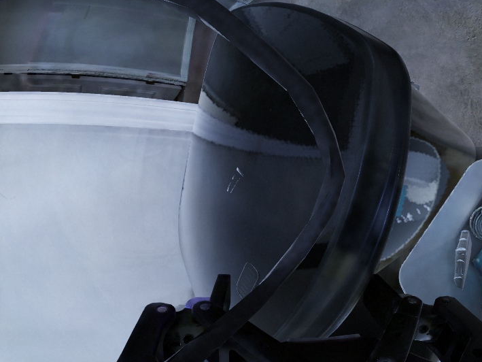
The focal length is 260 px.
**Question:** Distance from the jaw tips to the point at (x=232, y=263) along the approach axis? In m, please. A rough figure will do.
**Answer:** 0.04 metres.

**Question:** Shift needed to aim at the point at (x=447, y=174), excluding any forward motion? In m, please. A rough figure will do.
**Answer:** 0.24 metres to the right and 0.07 metres up.

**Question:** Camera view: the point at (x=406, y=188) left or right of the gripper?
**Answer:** Right.

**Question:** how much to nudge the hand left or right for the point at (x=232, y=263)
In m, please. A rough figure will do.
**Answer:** 0.05 metres to the left.

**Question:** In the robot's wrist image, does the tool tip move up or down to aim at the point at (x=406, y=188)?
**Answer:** Up.

